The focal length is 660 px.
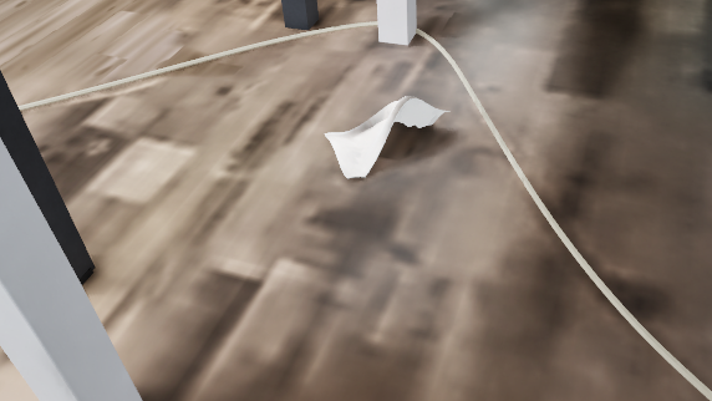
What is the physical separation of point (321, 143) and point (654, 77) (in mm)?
495

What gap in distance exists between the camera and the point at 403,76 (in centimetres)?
100.1

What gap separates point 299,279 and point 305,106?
33.3 cm

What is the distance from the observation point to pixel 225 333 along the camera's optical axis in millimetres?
662

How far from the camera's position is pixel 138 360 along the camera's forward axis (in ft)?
2.11

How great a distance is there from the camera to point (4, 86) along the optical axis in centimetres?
57.9

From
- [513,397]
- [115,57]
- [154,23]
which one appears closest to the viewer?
[513,397]

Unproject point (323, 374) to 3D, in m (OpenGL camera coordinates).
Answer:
(-0.031, -0.162, -0.618)

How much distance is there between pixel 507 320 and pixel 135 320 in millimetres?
376

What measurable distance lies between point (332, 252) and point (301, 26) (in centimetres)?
53.1

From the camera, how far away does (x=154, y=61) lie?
108.5 centimetres

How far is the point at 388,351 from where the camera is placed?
63.2 cm

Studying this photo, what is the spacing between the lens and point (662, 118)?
34.60 inches

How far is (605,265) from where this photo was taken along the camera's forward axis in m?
0.69

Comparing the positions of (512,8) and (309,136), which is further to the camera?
(512,8)

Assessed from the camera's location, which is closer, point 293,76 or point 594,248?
point 594,248

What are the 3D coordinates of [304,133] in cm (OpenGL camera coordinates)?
(-7.1, 9.1, -90.7)
